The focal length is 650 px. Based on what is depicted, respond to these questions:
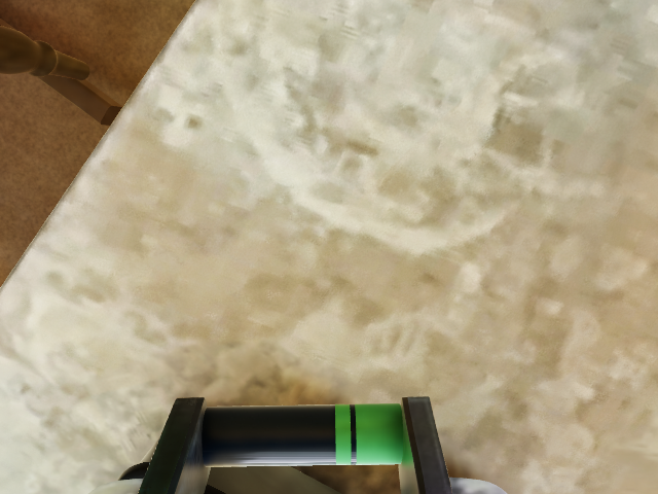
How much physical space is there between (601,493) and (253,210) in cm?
18.1

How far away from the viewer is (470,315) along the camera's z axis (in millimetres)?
238

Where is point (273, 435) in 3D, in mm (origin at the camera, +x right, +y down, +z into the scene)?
(-13, 44, 152)

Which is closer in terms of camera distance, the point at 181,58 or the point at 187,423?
the point at 187,423

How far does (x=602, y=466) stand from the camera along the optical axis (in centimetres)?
26.0

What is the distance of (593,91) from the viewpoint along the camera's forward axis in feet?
0.694

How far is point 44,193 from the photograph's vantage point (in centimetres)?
81.9

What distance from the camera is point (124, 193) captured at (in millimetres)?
224

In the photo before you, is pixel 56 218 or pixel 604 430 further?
pixel 604 430

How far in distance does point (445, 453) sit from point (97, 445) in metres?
0.138

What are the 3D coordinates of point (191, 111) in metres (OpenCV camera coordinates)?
(-0.045, -0.044, 0.215)

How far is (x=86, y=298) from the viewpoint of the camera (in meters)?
0.237

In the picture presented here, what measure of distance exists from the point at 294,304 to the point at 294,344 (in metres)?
0.016

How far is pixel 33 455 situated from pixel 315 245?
14.3 cm

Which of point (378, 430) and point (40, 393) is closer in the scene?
point (378, 430)

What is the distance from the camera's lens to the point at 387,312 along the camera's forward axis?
0.238 m

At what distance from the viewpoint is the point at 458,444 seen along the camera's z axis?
25.7 cm
